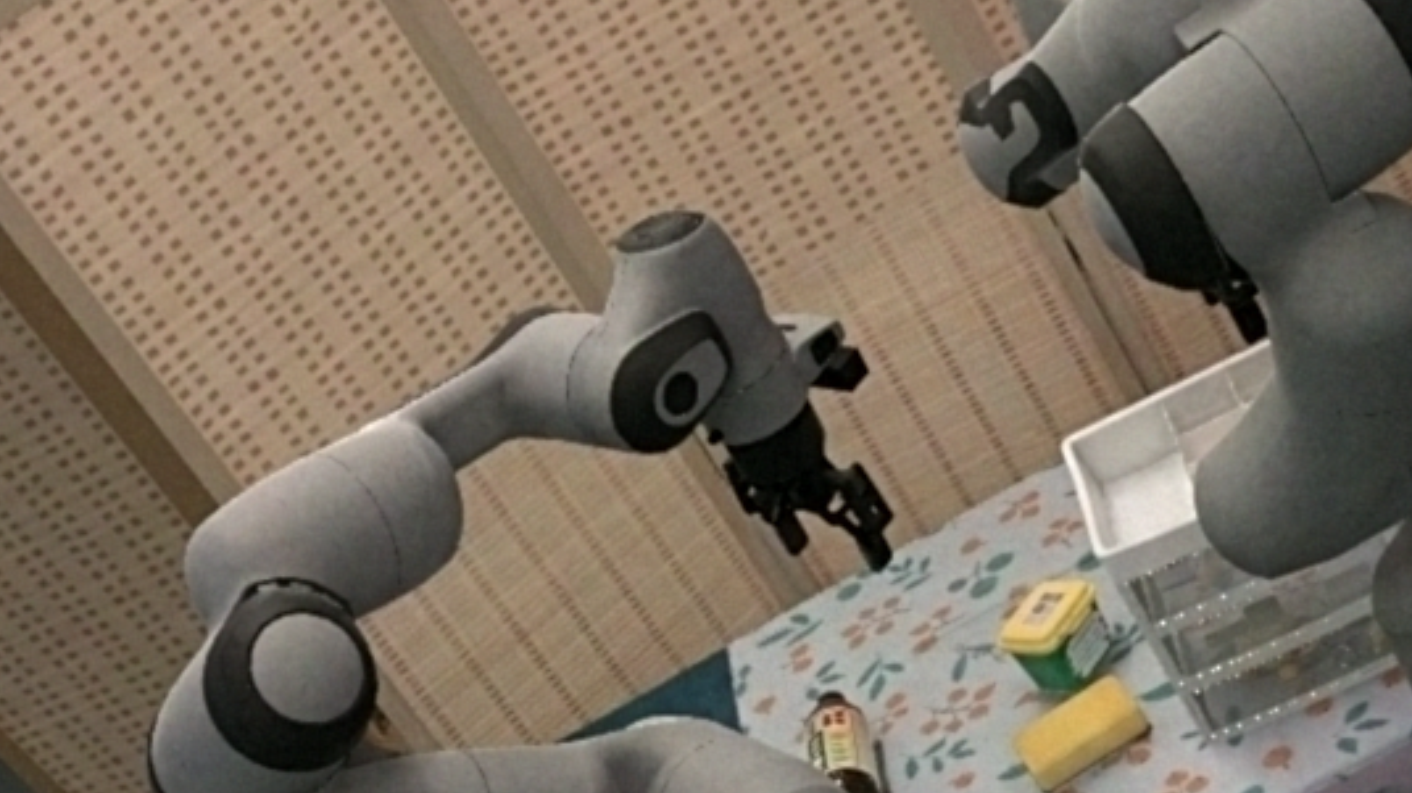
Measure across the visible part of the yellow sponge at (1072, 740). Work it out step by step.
True span ~ 11.2 cm
Opposite edges: (1027, 770), (1135, 700)
Apparent span = sqrt((1135 - 1027)**2 + (770 - 700)**2) = 129 px
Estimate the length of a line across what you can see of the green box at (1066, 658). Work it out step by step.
True span ~ 8.5 cm
Opposite edges: (1033, 681), (1108, 629)
Apparent span = sqrt((1108 - 1033)**2 + (681 - 629)**2) = 91 px
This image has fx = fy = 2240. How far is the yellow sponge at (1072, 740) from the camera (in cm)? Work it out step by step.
Distance from the camera = focal length * true span / apparent span = 2240 * 11.2 / 129 = 194.5 cm
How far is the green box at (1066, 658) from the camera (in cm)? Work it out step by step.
Distance from the camera = focal length * true span / apparent span = 2240 * 8.5 / 91 = 209.2 cm
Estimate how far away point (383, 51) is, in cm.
240.1
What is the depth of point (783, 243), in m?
2.538
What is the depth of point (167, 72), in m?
2.302
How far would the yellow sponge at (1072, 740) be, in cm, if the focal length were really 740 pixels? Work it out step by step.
Distance from the camera = focal length * true span / apparent span = 740 * 11.2 / 129 = 64.2 cm
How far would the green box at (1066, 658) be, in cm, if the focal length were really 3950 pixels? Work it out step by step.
Distance from the camera = focal length * true span / apparent span = 3950 * 8.5 / 91 = 369.0 cm
